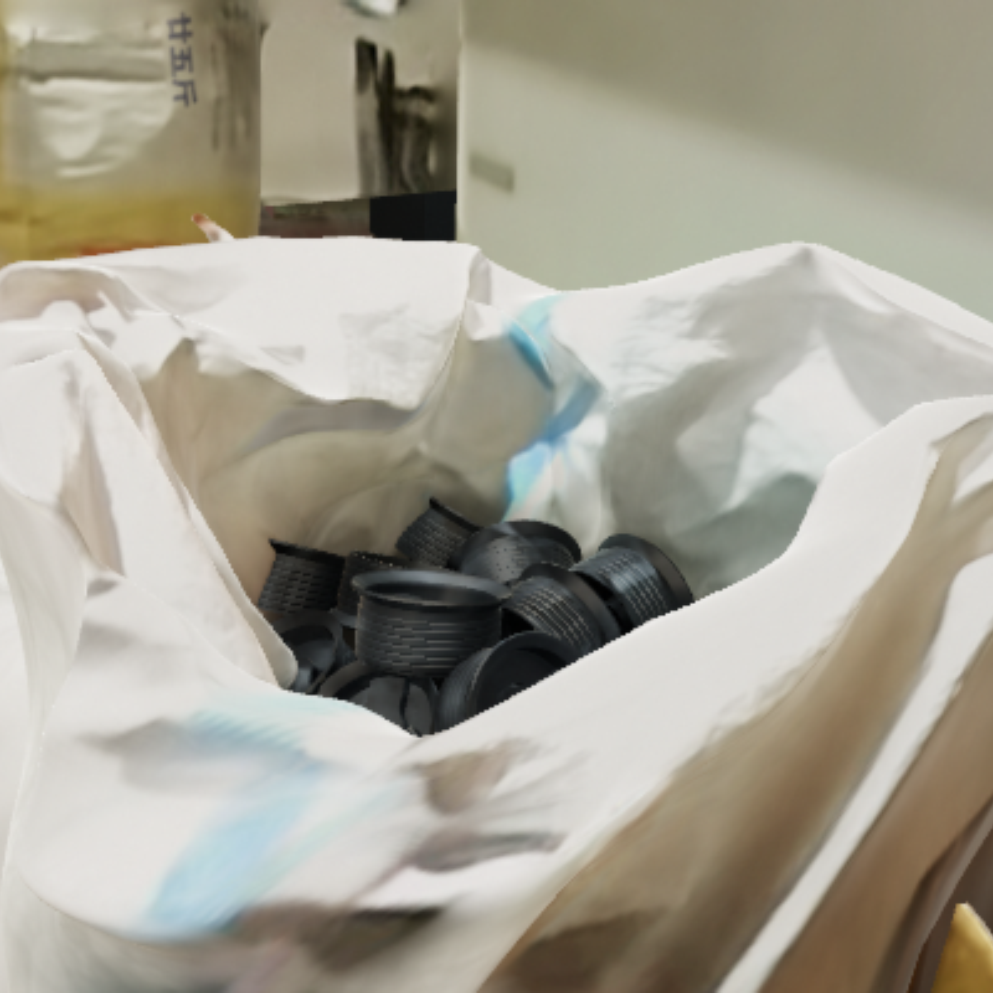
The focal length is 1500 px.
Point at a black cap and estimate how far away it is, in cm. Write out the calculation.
Position in the image: (438, 609)
Endpoints: (357, 620), (501, 627)
Apparent span = sqrt((501 - 357)^2 + (627 - 620)^2) = 144 px
True span: about 6.6 cm
Depth = focal length * true span / apparent span = 1500 * 6.6 / 144 = 68.8 cm
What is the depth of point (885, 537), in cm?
52.0
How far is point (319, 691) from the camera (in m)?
0.716
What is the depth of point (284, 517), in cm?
78.1
